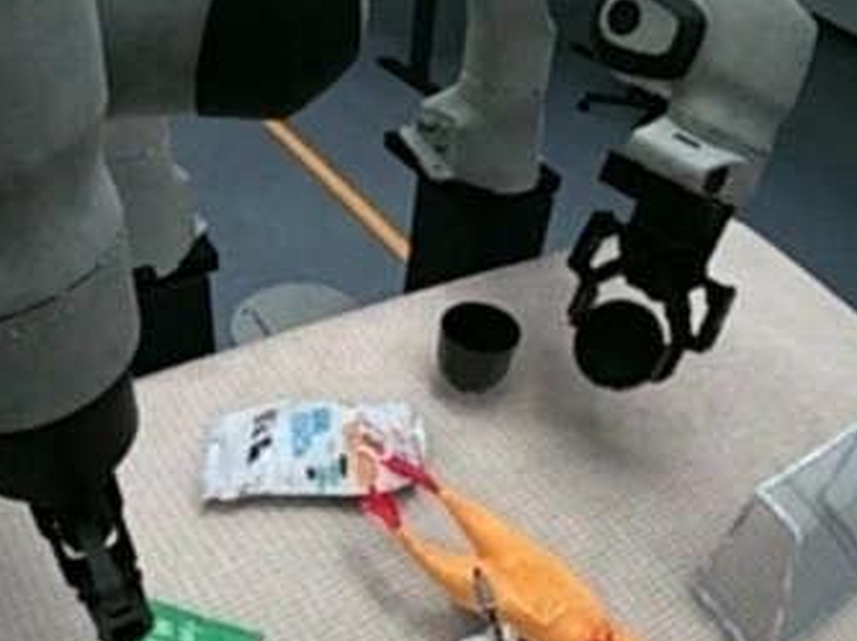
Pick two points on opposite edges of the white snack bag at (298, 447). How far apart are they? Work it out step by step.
Real size: about 18.3 cm
Edges: (206, 452), (424, 442)
Size in the image = sqrt((424 - 206)^2 + (452 - 442)^2) = 218 px
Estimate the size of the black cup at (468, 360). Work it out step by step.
Real size: about 9.0 cm
Edges: (458, 391), (489, 304)
Size in the image = sqrt((489 - 458)^2 + (391 - 304)^2) = 92 px
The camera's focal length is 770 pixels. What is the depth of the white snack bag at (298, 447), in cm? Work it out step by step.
Depth = focal length * real size / size in the image = 770 * 18.3 / 218 = 64.6 cm
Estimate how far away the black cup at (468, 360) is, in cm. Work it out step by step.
Depth = focal length * real size / size in the image = 770 * 9.0 / 92 = 75.3 cm
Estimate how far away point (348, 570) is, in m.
0.58
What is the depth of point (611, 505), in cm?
63.6
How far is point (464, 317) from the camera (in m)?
0.72
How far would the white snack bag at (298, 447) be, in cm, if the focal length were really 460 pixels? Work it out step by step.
Depth = focal length * real size / size in the image = 460 * 18.3 / 218 = 38.6 cm
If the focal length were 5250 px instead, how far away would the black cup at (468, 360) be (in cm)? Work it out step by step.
Depth = focal length * real size / size in the image = 5250 * 9.0 / 92 = 513.6 cm
